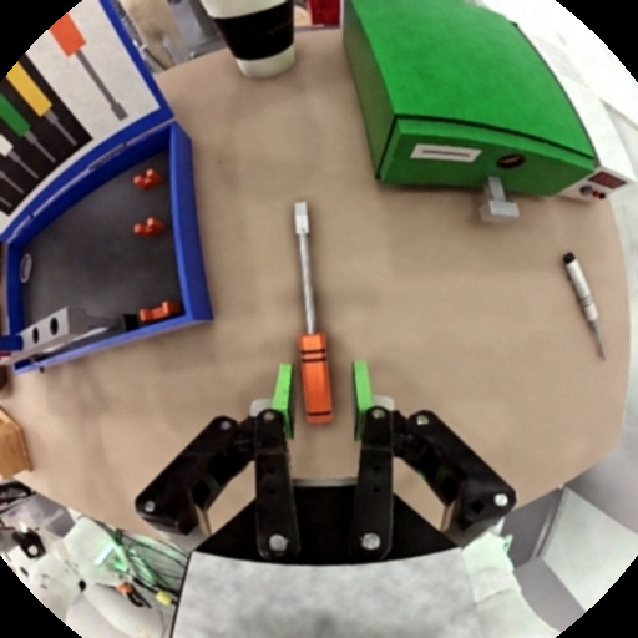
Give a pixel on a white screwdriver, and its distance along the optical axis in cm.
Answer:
[581, 280], 17.9 cm

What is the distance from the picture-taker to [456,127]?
0.390 feet

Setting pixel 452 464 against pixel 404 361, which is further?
pixel 404 361

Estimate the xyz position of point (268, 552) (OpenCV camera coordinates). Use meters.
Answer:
(-0.014, 0.063, 0.054)

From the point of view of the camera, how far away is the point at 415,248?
7.89 inches

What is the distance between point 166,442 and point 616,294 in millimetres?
524

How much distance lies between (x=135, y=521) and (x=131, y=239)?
327 millimetres

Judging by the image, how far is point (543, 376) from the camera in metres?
0.195

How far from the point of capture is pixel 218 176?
20.7cm

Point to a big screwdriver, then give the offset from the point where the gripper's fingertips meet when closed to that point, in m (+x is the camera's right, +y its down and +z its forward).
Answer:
(317, 400), offset (-0.004, 0.025, 0.034)

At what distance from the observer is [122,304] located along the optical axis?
204mm

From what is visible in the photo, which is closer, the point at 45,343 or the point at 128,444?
the point at 45,343

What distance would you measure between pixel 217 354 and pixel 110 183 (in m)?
0.220

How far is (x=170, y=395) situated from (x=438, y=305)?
0.781ft

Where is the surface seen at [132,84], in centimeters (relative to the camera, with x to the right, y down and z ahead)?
(-14.7, -18.5, 12.1)

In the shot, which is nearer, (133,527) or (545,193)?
(545,193)

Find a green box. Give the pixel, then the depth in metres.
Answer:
(420, 77), 0.115 metres

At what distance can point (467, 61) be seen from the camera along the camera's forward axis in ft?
0.371

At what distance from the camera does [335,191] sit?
0.665 ft

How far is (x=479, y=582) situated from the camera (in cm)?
21.3
